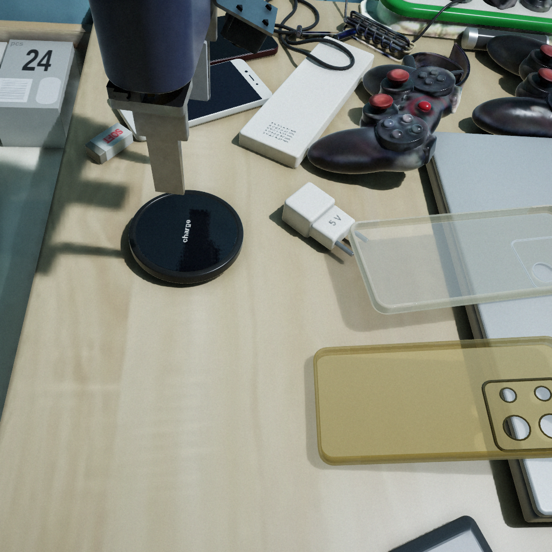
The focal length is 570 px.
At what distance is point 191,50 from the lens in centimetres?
27.0

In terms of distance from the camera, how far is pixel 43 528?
12.65 inches

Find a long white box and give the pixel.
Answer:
(264, 135)

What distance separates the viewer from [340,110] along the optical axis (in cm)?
56.3

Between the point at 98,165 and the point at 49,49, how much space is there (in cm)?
23.9

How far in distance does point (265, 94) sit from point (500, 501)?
1.322ft

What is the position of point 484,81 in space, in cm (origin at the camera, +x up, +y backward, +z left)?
(21.2, -61.6, -22.7)

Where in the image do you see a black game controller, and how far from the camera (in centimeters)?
(392, 144), 46.5 centimeters

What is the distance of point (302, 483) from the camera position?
35.0cm

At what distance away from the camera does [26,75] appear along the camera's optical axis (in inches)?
23.76

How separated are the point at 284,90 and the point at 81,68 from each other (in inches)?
11.15

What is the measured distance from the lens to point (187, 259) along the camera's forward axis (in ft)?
1.38

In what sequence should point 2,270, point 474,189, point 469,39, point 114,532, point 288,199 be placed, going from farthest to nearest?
point 469,39 > point 2,270 > point 474,189 > point 288,199 > point 114,532

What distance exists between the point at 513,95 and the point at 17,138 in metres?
0.53

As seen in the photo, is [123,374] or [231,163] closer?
[123,374]

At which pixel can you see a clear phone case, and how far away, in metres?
[422, 253], 0.434 metres

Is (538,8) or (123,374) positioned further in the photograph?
(538,8)

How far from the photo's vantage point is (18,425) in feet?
1.16

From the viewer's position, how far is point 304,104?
21.17 inches

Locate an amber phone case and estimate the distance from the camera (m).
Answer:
(443, 424), 0.362 m

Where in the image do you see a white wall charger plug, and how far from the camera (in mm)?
(308,221), 446 mm

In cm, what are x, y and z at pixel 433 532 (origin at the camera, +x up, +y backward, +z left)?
(-14.9, -32.8, -9.1)
